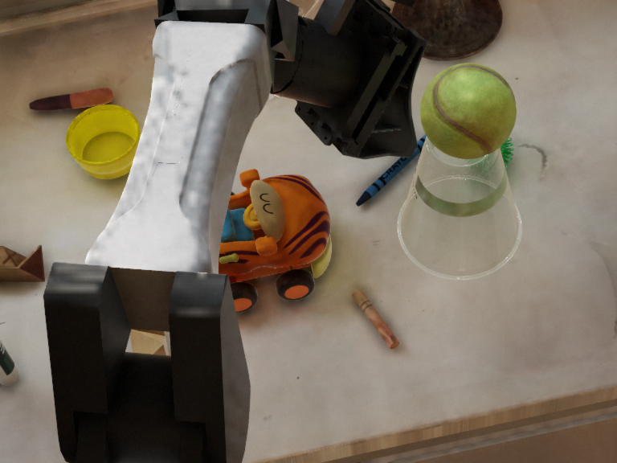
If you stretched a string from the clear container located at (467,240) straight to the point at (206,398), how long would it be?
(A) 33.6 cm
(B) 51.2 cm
(A) 33.6 cm
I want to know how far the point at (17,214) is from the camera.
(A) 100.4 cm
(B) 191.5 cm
(A) 100.4 cm
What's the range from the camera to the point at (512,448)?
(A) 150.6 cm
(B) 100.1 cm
(B) 100.1 cm
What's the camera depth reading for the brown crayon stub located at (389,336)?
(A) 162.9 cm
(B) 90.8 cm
(B) 90.8 cm
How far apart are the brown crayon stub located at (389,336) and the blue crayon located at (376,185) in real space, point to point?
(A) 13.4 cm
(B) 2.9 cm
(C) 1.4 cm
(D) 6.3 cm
(A) 13.4 cm
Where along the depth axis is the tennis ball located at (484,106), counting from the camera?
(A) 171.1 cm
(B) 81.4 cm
(B) 81.4 cm
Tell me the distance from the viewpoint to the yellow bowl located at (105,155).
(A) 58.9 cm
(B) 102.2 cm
(B) 102.2 cm
